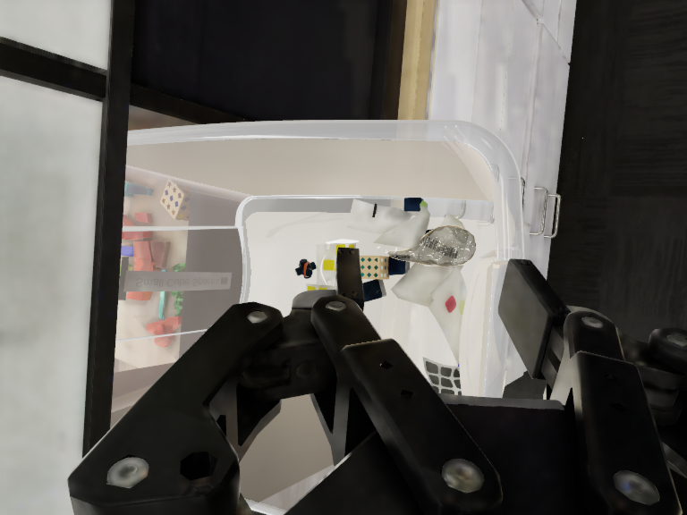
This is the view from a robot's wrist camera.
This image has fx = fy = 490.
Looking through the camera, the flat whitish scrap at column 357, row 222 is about 625 mm away.
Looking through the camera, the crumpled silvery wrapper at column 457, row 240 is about 563 mm away.
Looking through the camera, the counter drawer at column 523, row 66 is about 975 mm away.
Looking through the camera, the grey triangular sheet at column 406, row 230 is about 592 mm away.
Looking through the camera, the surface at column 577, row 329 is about 118 mm away.
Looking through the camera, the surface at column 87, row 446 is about 367 mm away.
